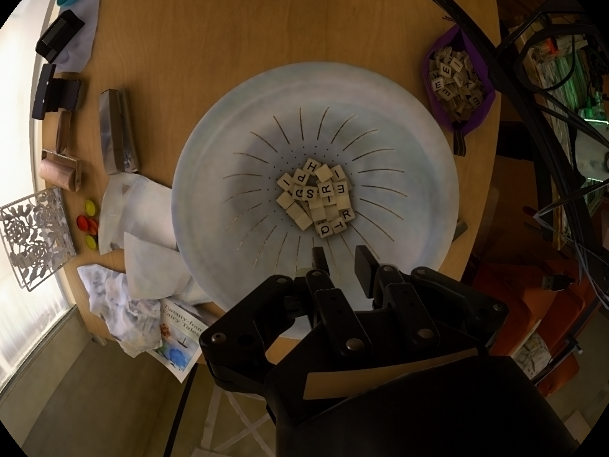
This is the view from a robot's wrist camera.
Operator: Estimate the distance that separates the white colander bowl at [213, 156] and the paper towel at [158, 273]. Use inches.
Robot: 10.7in
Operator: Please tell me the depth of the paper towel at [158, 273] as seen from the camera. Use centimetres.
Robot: 35.8cm
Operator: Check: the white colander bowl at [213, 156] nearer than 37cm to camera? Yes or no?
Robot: Yes
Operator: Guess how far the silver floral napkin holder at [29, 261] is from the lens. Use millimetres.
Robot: 232mm
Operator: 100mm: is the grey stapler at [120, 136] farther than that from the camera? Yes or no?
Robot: Yes
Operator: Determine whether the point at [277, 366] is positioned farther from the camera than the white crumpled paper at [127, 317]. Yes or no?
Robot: No
